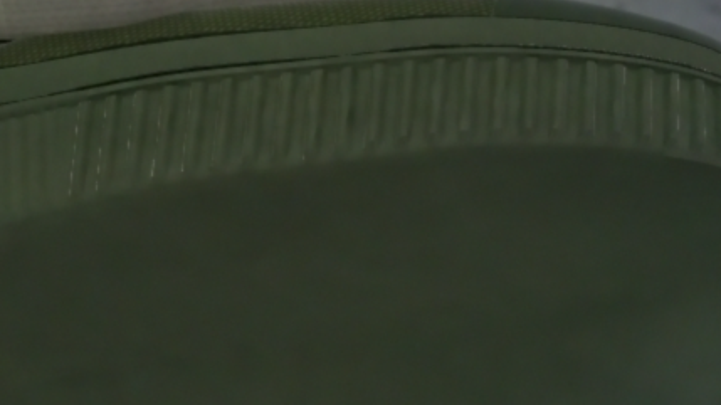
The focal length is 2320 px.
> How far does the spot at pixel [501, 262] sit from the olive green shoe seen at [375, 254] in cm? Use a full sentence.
The distance of the olive green shoe seen at [375, 254] from the spot at pixel [501, 262] is about 1.9 centimeters.
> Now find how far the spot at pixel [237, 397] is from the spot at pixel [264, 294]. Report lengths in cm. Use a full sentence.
The spot at pixel [264, 294] and the spot at pixel [237, 397] sit about 2.6 centimeters from each other.
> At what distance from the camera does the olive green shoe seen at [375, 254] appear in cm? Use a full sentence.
The olive green shoe seen at [375, 254] sits 33.3 centimeters from the camera.
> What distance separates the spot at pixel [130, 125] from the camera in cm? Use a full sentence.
The distance between the lens and the spot at pixel [130, 125] is 32.0 centimeters.
